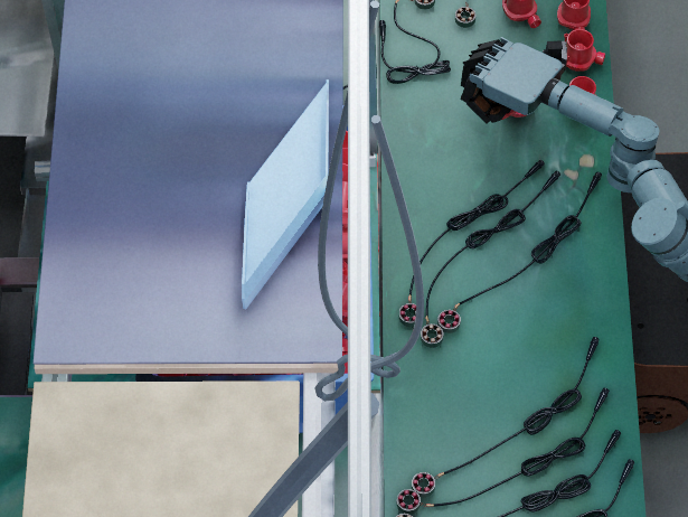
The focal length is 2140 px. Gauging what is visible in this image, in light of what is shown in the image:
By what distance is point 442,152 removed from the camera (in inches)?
139.21

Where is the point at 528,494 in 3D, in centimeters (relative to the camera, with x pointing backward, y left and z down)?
(-321.0, -27.7, 35.3)

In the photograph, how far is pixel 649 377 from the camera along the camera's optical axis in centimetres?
388.8

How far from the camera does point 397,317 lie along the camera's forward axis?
3.373 metres

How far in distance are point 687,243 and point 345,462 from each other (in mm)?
624

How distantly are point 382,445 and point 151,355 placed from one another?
0.611 metres

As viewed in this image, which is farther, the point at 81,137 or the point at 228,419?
the point at 81,137

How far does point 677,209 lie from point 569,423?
1.394 feet

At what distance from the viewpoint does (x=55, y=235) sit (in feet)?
9.332

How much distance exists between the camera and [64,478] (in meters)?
2.672

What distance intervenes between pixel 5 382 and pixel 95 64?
2.002ft

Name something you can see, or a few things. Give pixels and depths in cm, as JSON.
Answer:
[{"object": "red housing", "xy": [569, 10], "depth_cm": 361.4}, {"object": "light blue bin", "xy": [298, 180], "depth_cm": 288.1}, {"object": "black cable", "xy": [476, 213], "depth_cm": 345.9}, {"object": "stator", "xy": [417, 479], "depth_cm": 321.5}]

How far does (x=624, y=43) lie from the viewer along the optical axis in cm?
458.8

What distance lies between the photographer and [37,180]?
11.385 ft

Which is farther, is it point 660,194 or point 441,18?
point 441,18

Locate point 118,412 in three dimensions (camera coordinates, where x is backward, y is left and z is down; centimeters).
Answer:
(-272.0, 28.7, 19.5)

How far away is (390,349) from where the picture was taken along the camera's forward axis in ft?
10.965

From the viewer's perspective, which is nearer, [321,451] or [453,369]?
[321,451]
